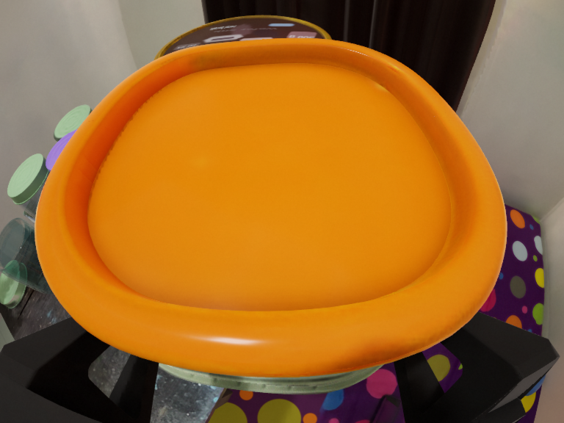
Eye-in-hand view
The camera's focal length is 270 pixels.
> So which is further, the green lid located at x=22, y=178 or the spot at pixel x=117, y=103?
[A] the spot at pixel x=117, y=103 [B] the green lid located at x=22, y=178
[B] the green lid located at x=22, y=178
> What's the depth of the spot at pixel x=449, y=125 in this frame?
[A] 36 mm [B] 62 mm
[B] 62 mm
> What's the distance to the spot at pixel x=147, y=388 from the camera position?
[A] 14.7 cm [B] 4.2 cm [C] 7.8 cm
[C] 7.8 cm
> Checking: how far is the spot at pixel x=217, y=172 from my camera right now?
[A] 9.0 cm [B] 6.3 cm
[B] 6.3 cm
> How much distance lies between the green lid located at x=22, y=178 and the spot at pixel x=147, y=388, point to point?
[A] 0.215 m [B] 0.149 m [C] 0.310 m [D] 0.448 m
[D] 0.448 m
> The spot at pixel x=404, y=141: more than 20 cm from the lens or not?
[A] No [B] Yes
[A] No
